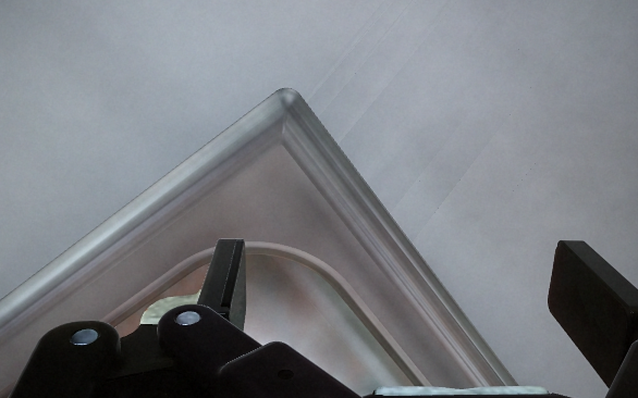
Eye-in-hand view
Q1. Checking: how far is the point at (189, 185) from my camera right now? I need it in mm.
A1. Somewhere near 240 millimetres.

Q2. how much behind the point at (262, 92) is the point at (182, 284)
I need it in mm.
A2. Something like 150 millimetres.

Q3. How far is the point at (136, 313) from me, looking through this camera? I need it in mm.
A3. Maybe 386 millimetres.

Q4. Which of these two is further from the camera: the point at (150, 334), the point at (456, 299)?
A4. The point at (456, 299) is farther.

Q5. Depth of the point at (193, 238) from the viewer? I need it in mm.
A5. 249 millimetres or so.

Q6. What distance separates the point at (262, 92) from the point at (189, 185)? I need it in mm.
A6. That's roughly 48 millimetres.

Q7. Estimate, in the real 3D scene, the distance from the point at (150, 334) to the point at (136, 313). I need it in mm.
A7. Looks like 284 millimetres.

